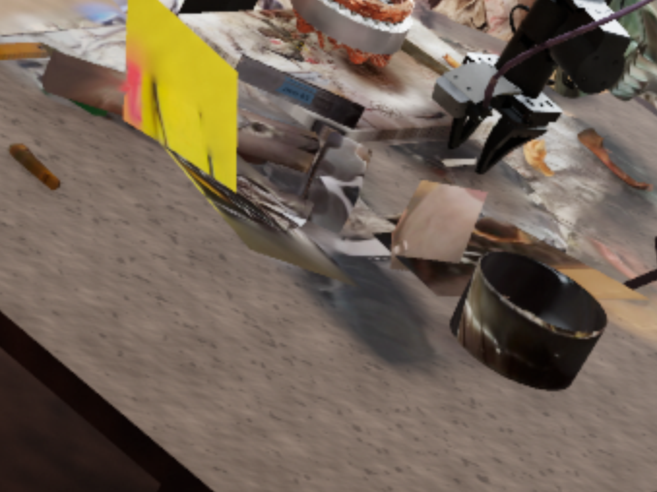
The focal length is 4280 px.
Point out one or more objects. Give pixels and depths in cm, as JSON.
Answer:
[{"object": "black motor housing cup", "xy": [512, 343], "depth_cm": 404.8}, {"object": "pinkish beige block", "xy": [437, 223], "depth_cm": 414.1}]

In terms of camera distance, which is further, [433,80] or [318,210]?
[433,80]

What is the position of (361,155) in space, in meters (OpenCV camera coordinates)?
(0.033, -0.090, 4.253)

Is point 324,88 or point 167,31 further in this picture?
point 324,88

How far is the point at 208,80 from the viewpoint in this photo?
406.6 cm

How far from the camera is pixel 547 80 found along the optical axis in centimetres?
444.6

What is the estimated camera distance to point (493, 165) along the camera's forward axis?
4.488m

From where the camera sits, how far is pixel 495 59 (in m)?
4.495

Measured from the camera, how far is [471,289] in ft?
13.384

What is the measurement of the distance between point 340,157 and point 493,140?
27.7 cm

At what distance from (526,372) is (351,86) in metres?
0.554

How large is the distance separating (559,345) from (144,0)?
53.0cm

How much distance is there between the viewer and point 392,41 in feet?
14.910

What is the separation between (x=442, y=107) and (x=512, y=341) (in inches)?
17.06

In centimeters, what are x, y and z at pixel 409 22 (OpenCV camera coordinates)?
(8.7, -24.0, 458.4)

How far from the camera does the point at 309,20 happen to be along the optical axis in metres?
4.530

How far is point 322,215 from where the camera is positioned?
417.4 cm

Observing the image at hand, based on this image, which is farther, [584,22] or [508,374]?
[584,22]
